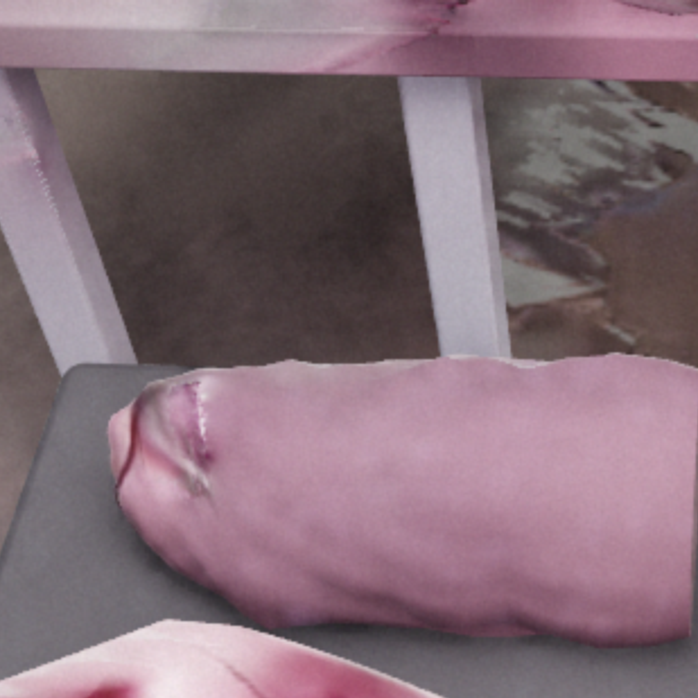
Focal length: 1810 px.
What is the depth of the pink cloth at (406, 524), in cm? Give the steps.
Physical span ≈ 11.4 cm
Opposite edges: (406, 359), (406, 627)
Span in pixels = 627 - 359 = 268 px
Distance from the camera = focal length · physical span / span in pixels = 1810 · 11.4 / 268 = 77.0 cm
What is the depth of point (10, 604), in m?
0.791
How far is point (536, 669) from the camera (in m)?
0.757
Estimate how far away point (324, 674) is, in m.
0.339
